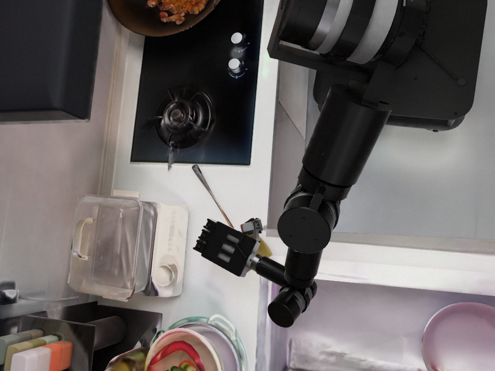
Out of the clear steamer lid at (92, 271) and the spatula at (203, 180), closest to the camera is the clear steamer lid.
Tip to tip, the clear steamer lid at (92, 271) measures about 0.28 meters.
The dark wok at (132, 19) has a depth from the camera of 1.36 meters.
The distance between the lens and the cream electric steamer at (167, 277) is 1.26 meters.
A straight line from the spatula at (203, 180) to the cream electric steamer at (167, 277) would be 0.32 meters long.
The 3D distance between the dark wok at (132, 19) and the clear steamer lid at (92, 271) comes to 0.83 meters.
